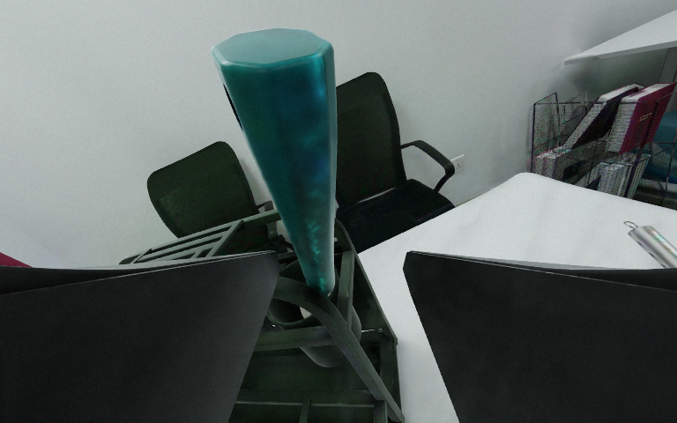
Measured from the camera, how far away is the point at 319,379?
307 millimetres

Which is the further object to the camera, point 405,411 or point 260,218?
point 405,411

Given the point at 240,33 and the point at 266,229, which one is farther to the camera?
the point at 266,229

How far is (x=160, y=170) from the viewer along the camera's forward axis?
1.035 meters

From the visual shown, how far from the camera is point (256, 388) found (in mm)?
330

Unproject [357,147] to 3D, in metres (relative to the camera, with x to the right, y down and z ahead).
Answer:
(0.094, -0.318, 1.061)

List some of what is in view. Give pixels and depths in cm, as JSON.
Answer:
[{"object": "silver metal utensil", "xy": [669, 254], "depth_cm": 23.4}, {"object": "teal handled utensil", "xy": [274, 85], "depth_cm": 3.6}]

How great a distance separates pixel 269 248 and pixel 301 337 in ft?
3.664

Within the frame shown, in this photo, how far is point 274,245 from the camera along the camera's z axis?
1.214m

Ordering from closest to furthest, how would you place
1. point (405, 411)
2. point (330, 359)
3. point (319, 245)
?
point (319, 245), point (330, 359), point (405, 411)

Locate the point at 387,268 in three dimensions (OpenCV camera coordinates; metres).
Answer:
(0.102, 0.119, 0.445)

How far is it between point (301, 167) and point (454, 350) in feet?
0.207

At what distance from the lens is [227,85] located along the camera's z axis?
0.038m

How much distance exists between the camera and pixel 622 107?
34.65 inches

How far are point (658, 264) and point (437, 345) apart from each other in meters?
0.449

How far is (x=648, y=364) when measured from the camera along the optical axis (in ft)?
0.073

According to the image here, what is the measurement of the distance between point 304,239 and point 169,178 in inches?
50.29

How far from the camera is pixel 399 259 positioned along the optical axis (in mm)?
452
